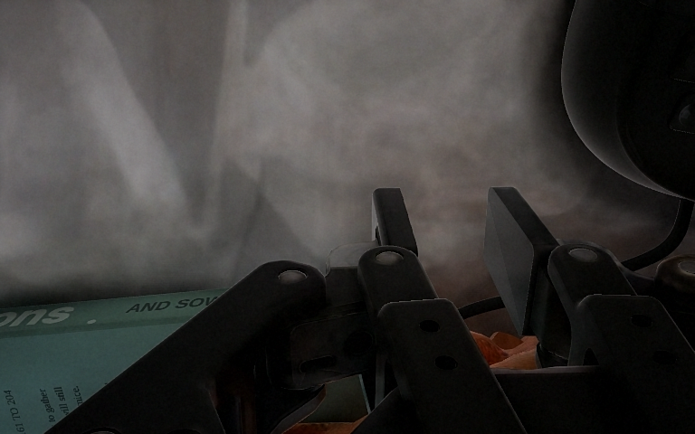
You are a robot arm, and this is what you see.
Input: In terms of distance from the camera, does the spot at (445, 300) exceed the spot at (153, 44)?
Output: No.
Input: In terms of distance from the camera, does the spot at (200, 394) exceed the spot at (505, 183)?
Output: No.
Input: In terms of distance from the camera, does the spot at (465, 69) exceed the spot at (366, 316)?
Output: Yes.
